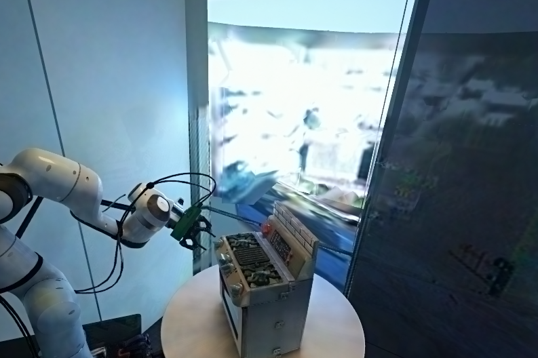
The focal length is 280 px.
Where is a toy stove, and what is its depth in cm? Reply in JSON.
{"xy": [266, 312], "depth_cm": 98.9}
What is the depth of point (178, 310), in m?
1.309
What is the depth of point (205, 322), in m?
1.259
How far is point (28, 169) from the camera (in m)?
0.610
